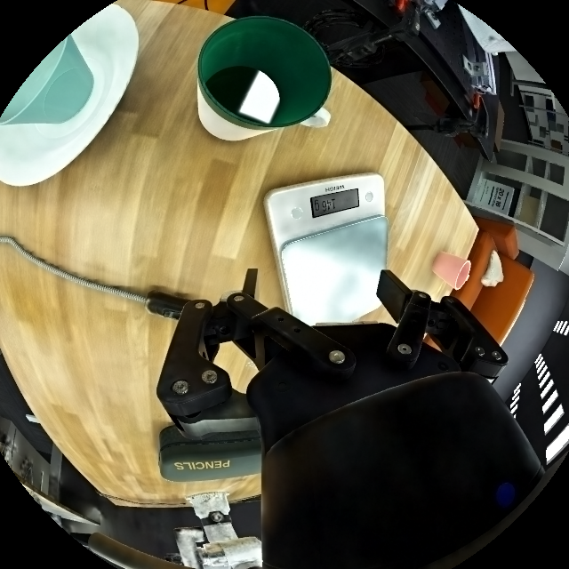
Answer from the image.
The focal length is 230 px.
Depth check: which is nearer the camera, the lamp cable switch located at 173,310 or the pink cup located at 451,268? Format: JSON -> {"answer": "lamp cable switch"}
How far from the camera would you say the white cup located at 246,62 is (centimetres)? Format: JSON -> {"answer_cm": 11.4}
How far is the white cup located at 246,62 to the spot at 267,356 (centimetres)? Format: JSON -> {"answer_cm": 20.4}
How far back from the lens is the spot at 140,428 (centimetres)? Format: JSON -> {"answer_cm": 29.3}
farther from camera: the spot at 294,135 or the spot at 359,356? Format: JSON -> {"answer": "spot at 294,135"}
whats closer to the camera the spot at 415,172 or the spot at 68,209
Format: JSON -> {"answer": "spot at 68,209"}
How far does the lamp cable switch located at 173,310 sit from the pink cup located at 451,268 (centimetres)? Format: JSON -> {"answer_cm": 44.6}
